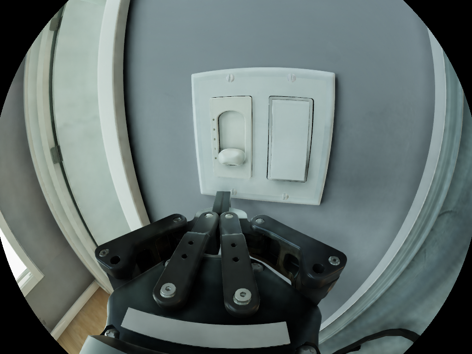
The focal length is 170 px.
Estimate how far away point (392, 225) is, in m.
0.128
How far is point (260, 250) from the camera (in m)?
0.094
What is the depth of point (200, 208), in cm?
17.6
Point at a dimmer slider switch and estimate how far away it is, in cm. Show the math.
Position in the image: (238, 154)
Endpoints: (218, 155), (245, 157)
Size in the image = sqrt((245 - 218)^2 + (157 - 155)^2) = 27 px
Actual size ≈ 2.2 cm
Distance from the camera = focal length * actual size / size in the image = 170 * 2.2 / 27 = 13.9 cm
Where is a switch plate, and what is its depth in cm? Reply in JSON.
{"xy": [243, 120], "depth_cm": 12.5}
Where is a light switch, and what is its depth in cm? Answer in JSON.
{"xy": [289, 128], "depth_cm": 11.6}
